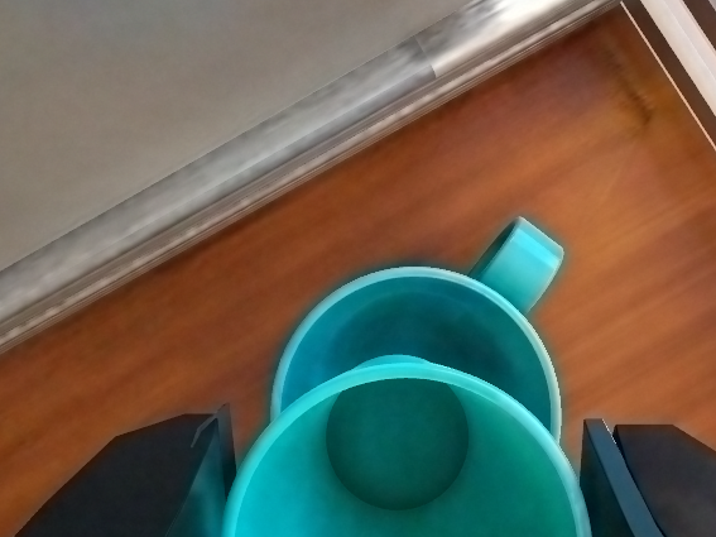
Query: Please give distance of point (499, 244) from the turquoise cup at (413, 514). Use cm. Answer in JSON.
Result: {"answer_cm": 6.5}
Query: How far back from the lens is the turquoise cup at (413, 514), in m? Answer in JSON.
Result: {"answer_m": 0.120}
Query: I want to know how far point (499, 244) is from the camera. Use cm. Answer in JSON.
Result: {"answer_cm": 15.2}
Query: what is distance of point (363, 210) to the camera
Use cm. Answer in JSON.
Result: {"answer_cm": 17.4}
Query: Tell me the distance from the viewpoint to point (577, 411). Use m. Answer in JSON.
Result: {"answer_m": 0.171}
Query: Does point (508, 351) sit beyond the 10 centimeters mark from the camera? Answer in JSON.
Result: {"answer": true}
